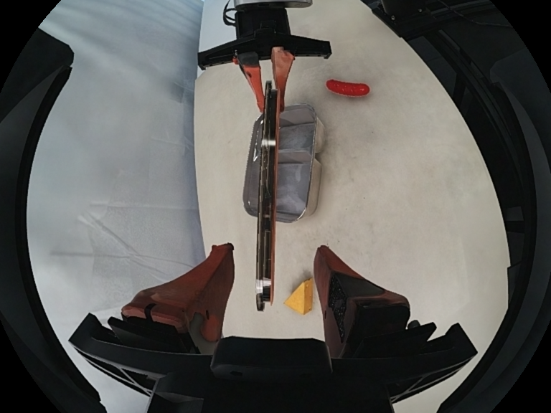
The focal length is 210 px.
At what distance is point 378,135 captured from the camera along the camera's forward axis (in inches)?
12.36

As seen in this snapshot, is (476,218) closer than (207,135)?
Yes

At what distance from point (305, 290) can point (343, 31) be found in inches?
23.11

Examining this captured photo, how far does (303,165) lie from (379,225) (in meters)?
0.187

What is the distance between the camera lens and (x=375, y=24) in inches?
11.78

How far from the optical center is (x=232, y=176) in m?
0.534

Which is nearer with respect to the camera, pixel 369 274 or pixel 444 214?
pixel 444 214

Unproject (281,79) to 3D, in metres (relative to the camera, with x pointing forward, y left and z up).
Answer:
(0.200, -0.007, 0.142)

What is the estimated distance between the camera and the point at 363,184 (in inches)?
12.97

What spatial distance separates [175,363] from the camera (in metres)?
0.035

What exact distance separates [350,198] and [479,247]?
0.802 ft

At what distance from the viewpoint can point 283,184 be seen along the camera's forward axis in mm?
429

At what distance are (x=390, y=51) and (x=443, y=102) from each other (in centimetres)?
15.8

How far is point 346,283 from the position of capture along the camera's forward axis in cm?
7.7

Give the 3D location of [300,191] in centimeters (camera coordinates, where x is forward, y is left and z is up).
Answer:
(40.2, -5.0, 3.0)

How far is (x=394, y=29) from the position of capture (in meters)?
0.265

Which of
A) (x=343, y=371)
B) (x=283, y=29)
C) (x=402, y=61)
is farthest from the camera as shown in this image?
(x=402, y=61)

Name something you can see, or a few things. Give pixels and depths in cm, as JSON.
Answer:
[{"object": "dark clear lid", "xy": [270, 171], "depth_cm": 15.4}, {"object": "yellow cheese", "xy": [305, 295], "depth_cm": 34.8}, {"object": "red sausage", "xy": [349, 91], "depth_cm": 32.4}]
